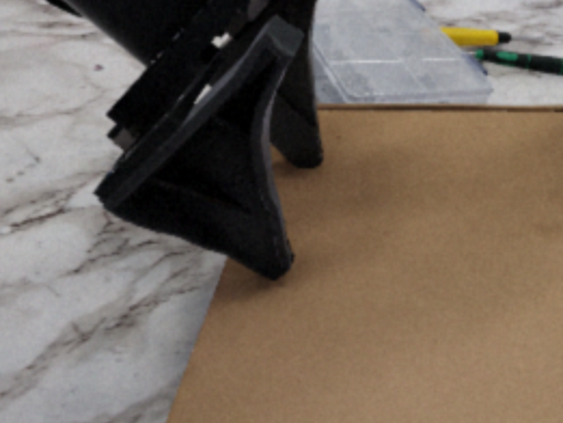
### Please give distance of pixel (46, 275) from the brown cardboard box at (421, 290). Tell me briefly.
About 210 mm, straight-line.

### What depth would a depth sensor at the camera report for pixel (130, 93)? Answer in a sentence.
The depth is 280 mm.

### Report the depth value at the brown cardboard box at (421, 290). Tell me briefly.
Looks like 298 mm.

### What's the z-distance of pixel (492, 374) from the camera? Answer in a sentence.
It's roughly 261 mm from the lens.

